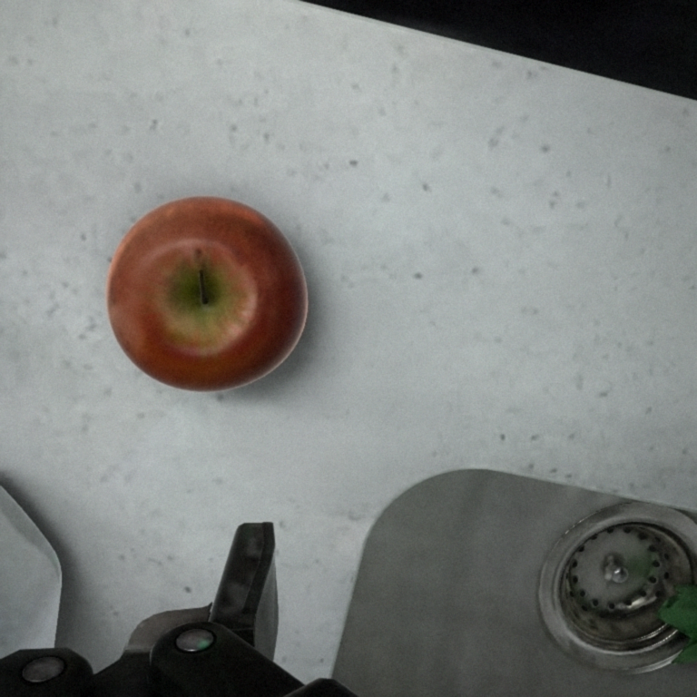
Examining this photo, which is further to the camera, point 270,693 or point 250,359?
point 250,359

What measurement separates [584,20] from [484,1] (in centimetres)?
13.9

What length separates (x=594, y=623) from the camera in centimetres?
53.3

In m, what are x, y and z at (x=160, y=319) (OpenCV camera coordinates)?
(-0.057, -0.009, 0.255)

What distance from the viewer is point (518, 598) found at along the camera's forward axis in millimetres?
508

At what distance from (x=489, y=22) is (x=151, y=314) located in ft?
3.269

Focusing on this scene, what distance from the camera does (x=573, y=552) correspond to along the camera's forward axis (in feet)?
1.657

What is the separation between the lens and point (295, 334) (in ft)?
0.884

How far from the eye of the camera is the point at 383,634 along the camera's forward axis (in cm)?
51.0

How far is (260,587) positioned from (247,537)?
0.72 inches

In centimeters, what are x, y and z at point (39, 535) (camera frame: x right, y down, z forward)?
(-11.5, 7.0, 31.1)

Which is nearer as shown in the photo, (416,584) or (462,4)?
(416,584)

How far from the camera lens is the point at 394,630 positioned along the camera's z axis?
51.0 centimetres

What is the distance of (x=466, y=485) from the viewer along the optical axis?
48.9cm

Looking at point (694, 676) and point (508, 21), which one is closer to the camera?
point (694, 676)

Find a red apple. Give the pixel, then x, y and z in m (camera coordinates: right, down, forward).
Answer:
[199, 332], at (-0.046, -0.005, 0.259)

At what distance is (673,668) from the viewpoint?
0.522 m

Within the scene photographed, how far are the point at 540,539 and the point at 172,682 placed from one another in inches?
16.75
